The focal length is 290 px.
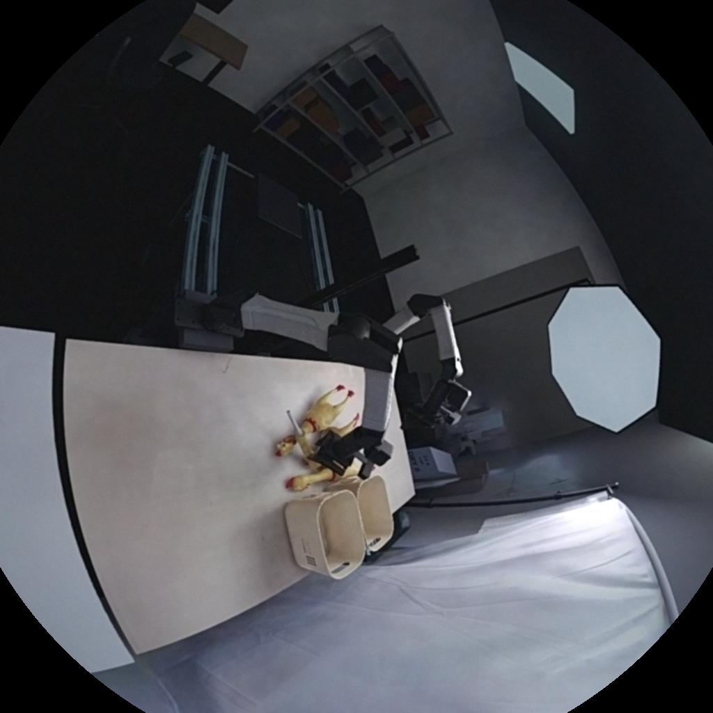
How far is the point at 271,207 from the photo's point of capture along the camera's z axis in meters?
0.96

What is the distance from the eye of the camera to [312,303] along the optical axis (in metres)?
0.82

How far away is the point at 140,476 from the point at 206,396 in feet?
0.86

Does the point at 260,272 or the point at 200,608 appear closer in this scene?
the point at 200,608

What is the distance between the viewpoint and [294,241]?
3.543 ft

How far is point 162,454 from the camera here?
19.58 inches

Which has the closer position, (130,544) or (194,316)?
(130,544)

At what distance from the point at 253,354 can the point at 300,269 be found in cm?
49.3

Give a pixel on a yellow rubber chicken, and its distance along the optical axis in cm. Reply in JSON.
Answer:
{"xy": [312, 423], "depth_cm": 85.0}

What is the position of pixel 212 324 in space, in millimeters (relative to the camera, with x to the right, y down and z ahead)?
(-334, -74, 603)

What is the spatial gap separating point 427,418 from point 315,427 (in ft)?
1.30

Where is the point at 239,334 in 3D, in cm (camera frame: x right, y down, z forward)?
(-30.1, -5.7, 69.4)

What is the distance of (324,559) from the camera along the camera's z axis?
59.7 cm

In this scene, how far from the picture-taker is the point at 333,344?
503 millimetres

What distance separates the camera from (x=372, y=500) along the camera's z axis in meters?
0.93

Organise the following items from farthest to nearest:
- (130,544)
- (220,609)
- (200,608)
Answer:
(220,609) → (200,608) → (130,544)

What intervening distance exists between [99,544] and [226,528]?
317 mm

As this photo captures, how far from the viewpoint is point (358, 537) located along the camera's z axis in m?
0.75
